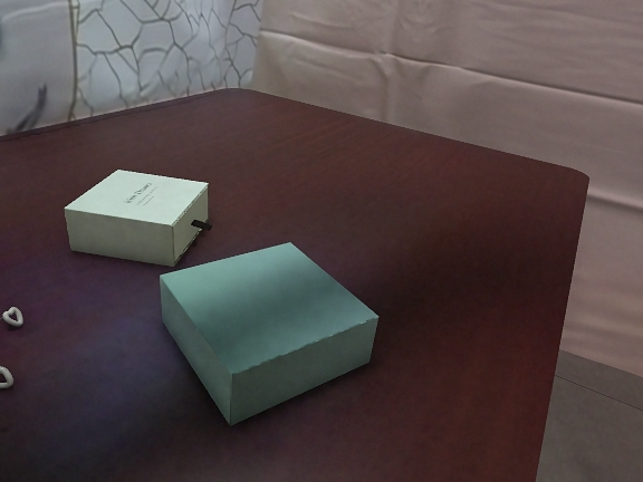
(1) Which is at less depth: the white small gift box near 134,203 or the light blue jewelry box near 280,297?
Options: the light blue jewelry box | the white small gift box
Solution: the light blue jewelry box
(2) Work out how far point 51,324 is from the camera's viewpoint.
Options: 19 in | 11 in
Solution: 11 in
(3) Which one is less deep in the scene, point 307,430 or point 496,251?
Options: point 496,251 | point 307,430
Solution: point 307,430
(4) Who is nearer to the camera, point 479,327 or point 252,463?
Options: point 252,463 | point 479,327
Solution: point 252,463
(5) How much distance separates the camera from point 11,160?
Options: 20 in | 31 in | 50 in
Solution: 20 in
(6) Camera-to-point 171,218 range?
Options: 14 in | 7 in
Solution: 14 in
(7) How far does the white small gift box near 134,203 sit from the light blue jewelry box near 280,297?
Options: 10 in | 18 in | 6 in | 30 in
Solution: 6 in
